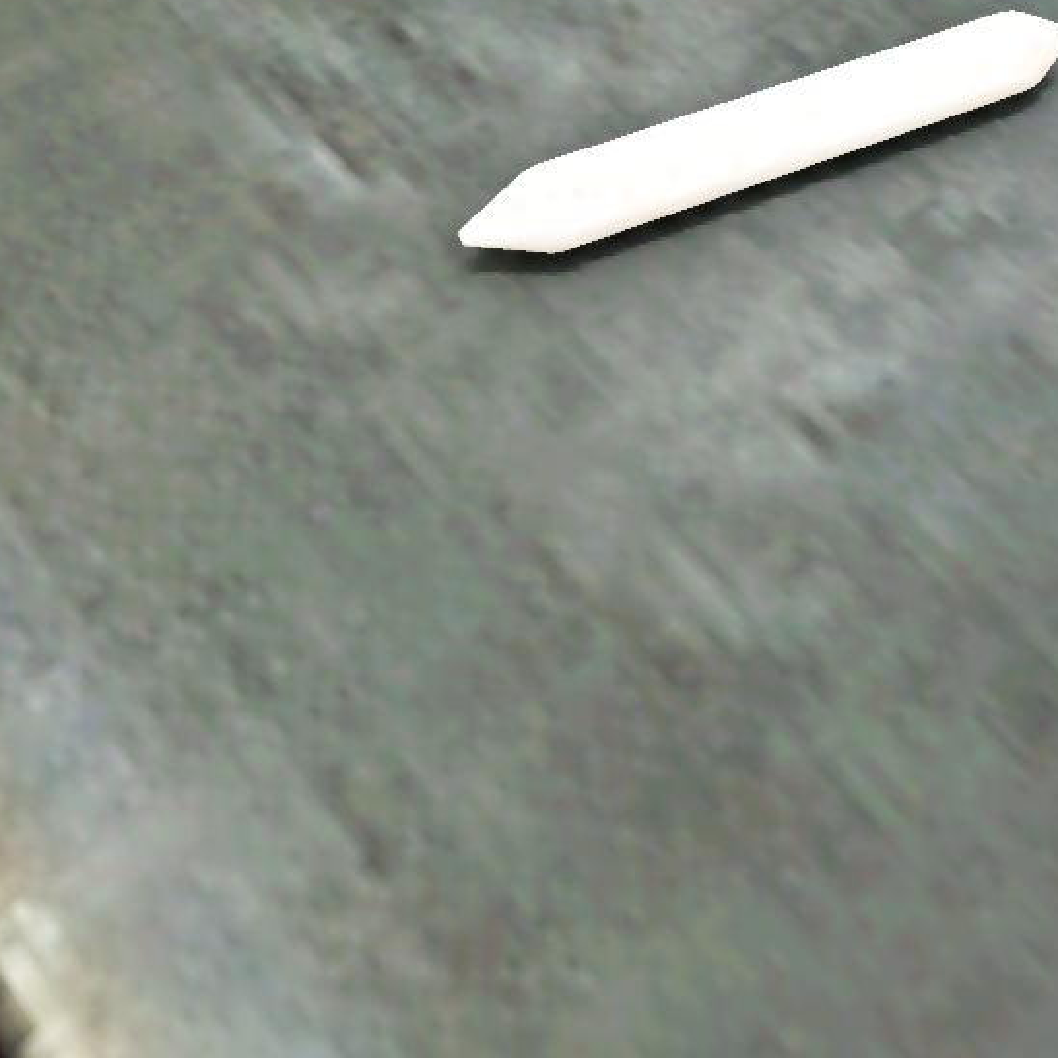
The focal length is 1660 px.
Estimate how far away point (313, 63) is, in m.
0.249
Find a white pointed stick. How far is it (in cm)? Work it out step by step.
Pixel: (523, 214)
Endpoints: (750, 95), (777, 176)
Size in pixels = √((777 - 750)² + (176 - 95)²) = 85 px
Real size ≈ 1.2 cm
Distance = focal length · real size / size in pixels = 1660 · 1.2 / 85 = 23.4 cm
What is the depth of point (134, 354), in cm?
21.6
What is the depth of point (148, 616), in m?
0.194
